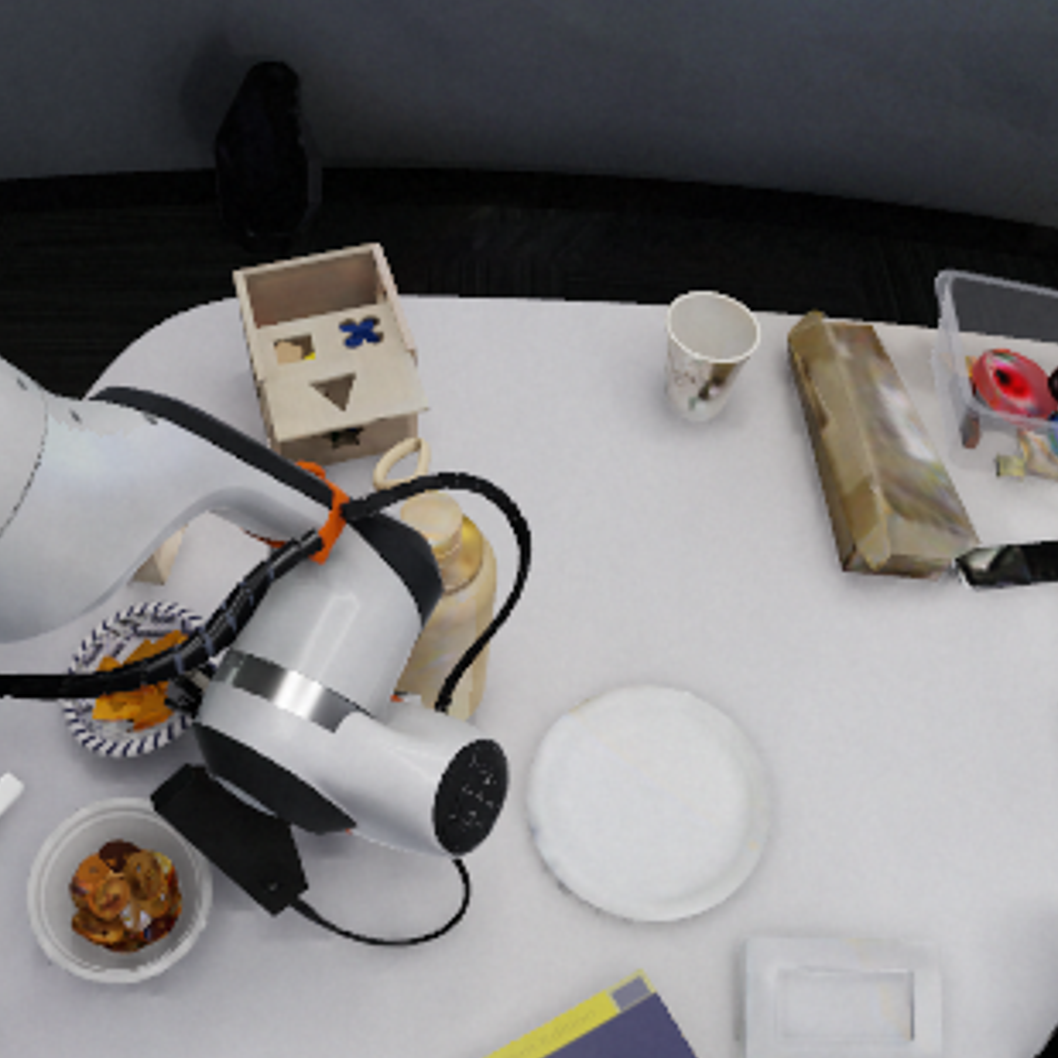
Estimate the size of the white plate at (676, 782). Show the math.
True size ~ 20.1 cm
Opposite edges: (528, 802), (769, 802)
Size in the image = 769 - 528 = 241 px
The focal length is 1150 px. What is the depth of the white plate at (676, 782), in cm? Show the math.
Distance = focal length * true size / size in the image = 1150 * 20.1 / 241 = 95.9 cm
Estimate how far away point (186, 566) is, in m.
1.04
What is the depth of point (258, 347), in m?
0.97
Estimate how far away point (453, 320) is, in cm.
116.7
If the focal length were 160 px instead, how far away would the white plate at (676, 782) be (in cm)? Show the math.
Distance = focal length * true size / size in the image = 160 * 20.1 / 241 = 13.3 cm
